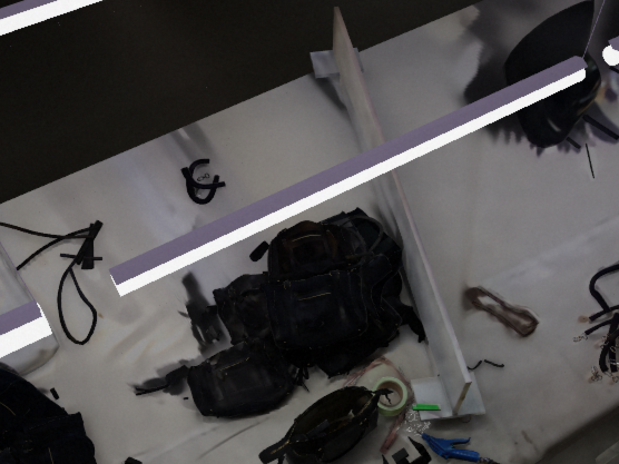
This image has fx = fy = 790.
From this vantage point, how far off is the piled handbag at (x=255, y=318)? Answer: approximately 2.55 meters
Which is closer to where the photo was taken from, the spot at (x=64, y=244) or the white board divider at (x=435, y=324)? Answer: the white board divider at (x=435, y=324)
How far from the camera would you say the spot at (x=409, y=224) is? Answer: approximately 2.54 meters
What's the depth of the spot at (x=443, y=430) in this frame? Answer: approximately 2.47 meters
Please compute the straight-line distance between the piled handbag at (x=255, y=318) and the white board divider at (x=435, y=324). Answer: approximately 0.57 meters
